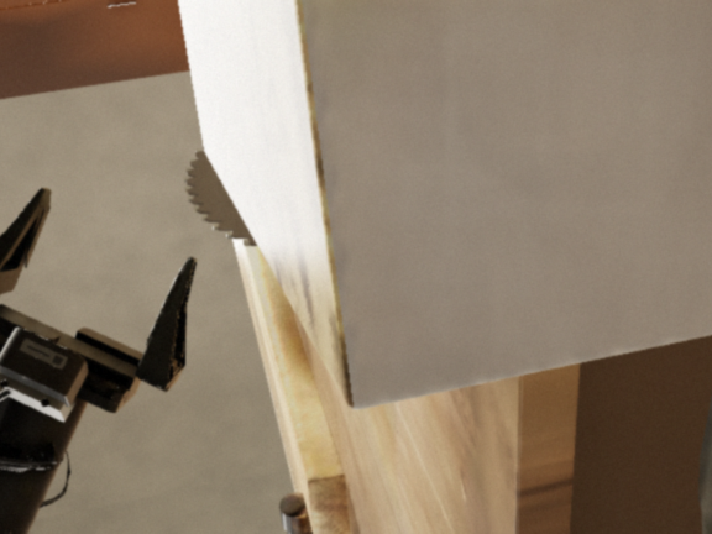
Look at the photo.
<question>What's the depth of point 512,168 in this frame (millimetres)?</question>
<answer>104 millimetres</answer>
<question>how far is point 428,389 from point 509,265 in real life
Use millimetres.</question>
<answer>17 millimetres</answer>
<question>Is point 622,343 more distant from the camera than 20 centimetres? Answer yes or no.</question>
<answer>no</answer>
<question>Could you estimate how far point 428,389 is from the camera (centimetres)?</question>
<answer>11.0 centimetres</answer>
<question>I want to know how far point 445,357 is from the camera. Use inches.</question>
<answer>4.3 inches</answer>
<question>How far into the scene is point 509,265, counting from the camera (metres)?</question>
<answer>0.107 metres</answer>
